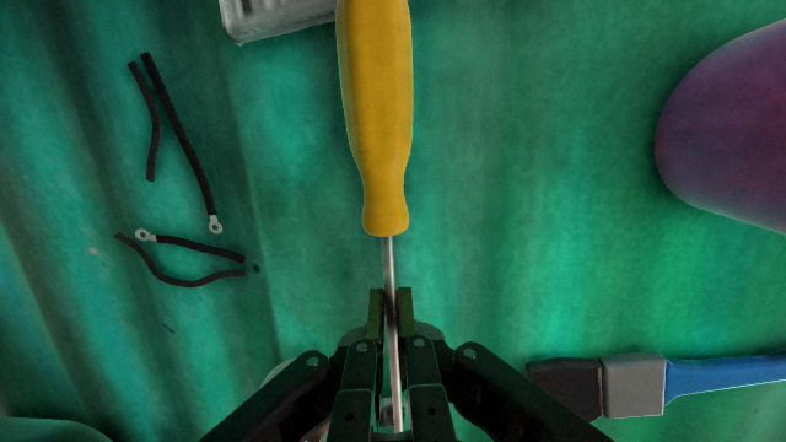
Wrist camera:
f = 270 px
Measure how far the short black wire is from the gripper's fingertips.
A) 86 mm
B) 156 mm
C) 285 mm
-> B) 156 mm
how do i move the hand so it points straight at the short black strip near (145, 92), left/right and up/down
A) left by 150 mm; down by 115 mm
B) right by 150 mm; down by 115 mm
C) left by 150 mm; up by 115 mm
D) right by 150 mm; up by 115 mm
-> C) left by 150 mm; up by 115 mm
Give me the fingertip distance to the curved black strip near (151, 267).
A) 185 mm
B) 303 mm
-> A) 185 mm
